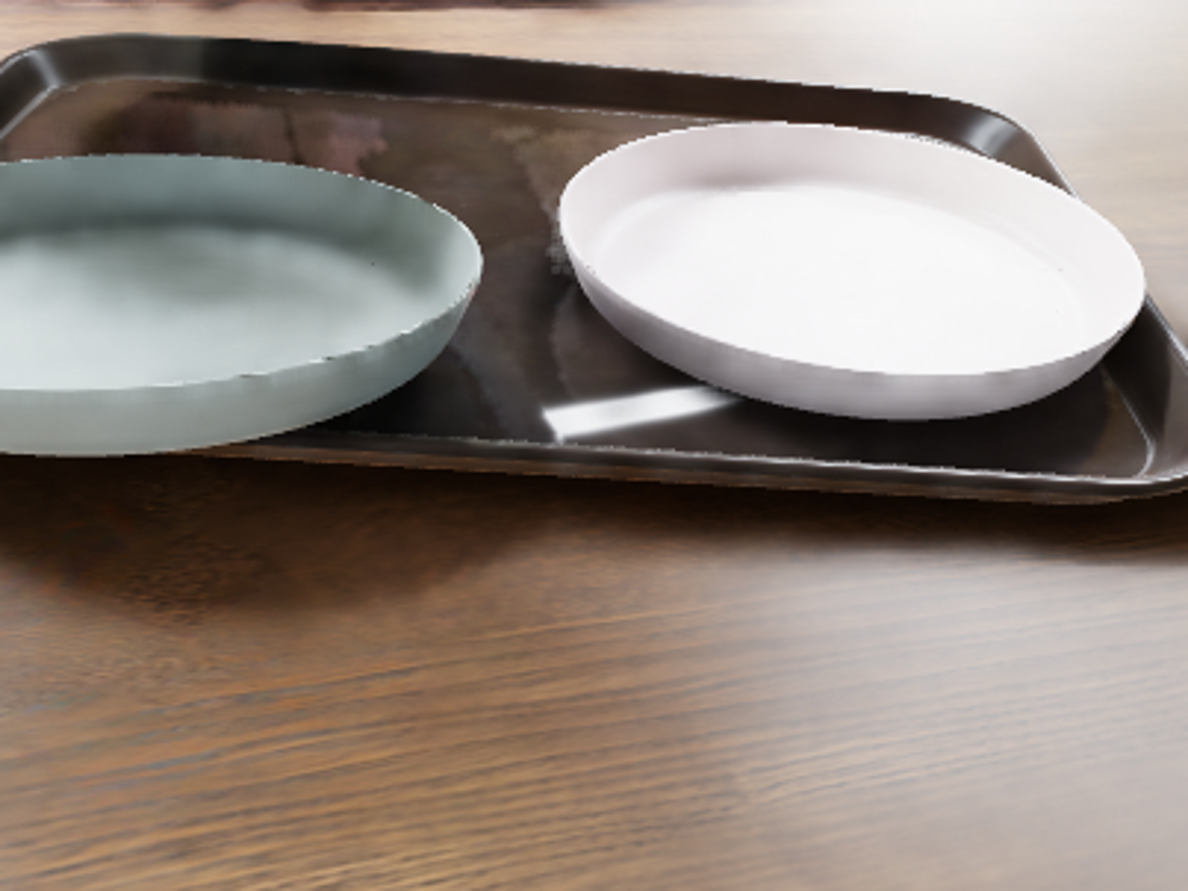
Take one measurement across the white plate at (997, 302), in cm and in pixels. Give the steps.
Physical span ≈ 18.3 cm
Edge pixels: (563, 236), (1140, 308)
Span in pixels = √((1140 - 563)² + (308 - 236)²) = 581 px
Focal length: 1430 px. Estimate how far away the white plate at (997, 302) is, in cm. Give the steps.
Distance = focal length × physical span / span in pixels = 1430 × 18.3 / 581 = 45.0 cm
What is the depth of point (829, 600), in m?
0.33
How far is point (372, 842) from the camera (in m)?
0.26
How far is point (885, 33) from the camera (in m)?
0.74
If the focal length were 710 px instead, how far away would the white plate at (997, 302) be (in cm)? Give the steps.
Distance = focal length × physical span / span in pixels = 710 × 18.3 / 581 = 22.4 cm
